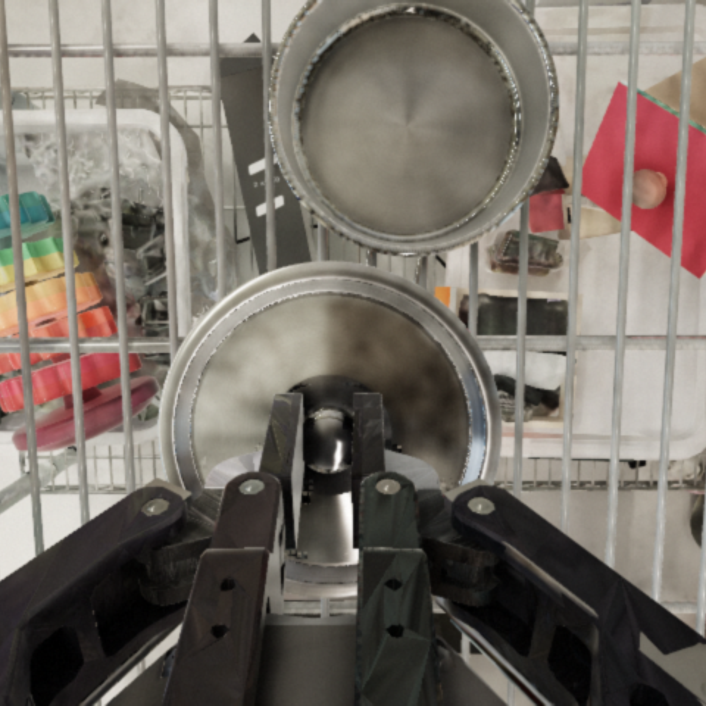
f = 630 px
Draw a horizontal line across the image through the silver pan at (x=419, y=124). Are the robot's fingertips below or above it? below
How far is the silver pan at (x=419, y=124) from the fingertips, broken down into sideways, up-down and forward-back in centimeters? 3.2 right, 6.7 up, 10.7 forward
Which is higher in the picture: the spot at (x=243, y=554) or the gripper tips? the gripper tips
